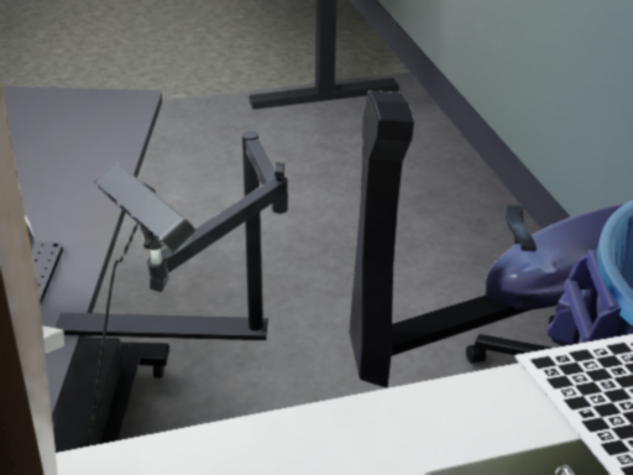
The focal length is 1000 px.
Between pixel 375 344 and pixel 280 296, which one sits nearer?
pixel 375 344

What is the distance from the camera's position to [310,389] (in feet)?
9.248

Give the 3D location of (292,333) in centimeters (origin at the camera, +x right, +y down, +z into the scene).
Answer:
(-7.3, 28.9, 301.6)

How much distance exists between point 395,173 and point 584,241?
847 mm

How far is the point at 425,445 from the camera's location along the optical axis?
1455 mm

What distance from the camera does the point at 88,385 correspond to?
8.309 feet

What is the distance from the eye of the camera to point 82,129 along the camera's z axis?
236.6 cm

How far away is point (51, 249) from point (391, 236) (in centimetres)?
67.1

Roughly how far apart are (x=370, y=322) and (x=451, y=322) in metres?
0.294

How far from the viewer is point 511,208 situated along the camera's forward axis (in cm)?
236.7

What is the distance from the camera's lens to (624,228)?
6.647ft

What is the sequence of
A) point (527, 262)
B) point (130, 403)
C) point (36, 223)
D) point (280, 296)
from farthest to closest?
1. point (280, 296)
2. point (130, 403)
3. point (527, 262)
4. point (36, 223)

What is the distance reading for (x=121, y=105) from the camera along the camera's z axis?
246.6cm

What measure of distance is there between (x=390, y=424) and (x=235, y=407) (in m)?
1.323

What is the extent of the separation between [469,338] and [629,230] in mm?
1019

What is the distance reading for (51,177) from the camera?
218.6cm

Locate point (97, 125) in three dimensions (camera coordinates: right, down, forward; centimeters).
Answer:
(-52.2, -26.6, 238.1)

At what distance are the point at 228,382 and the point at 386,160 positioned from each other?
115.8 cm

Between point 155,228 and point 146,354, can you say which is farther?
point 146,354

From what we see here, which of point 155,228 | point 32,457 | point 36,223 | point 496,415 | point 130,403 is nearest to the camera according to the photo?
point 32,457

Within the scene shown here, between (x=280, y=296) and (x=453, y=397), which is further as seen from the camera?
(x=280, y=296)

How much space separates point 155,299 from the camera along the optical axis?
10.302 ft

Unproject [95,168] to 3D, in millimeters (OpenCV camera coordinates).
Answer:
(-489, -152, 2218)
